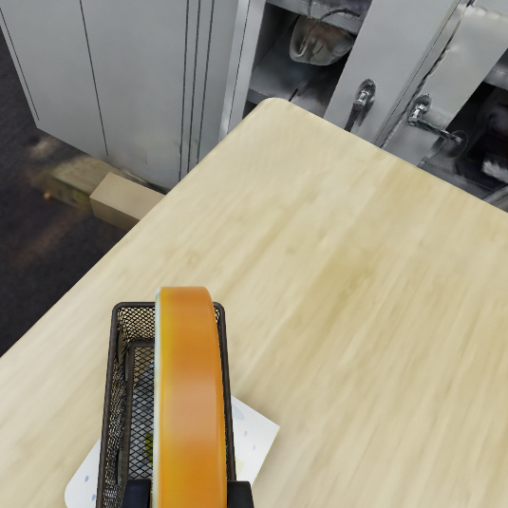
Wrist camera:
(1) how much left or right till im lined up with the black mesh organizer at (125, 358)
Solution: 3.9cm to the left.
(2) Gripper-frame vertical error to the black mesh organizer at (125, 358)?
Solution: 1.1cm down.
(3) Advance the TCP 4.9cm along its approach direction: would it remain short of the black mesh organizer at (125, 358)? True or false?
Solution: True.
